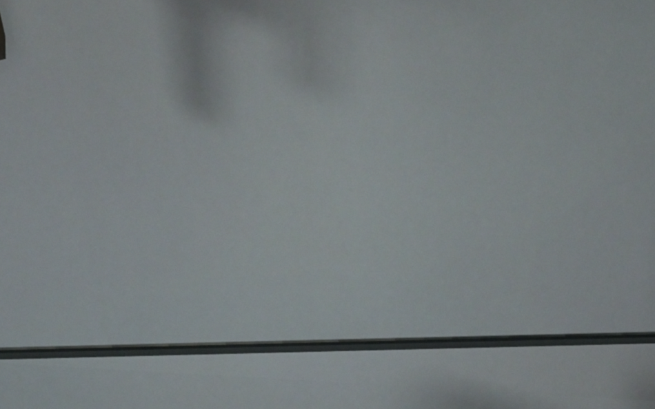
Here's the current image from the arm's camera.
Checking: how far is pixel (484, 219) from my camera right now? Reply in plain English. The z-distance from the camera to pixel (484, 219) is 15.6 centimetres.
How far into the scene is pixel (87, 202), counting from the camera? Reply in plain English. Pixel (87, 202) has a depth from the camera of 14.9 centimetres.
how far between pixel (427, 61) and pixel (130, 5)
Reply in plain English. The distance separating pixel (427, 61) and pixel (130, 5) is roughly 5.4 centimetres.
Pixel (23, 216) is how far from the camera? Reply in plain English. The depth of pixel (23, 216) is 15.0 centimetres.
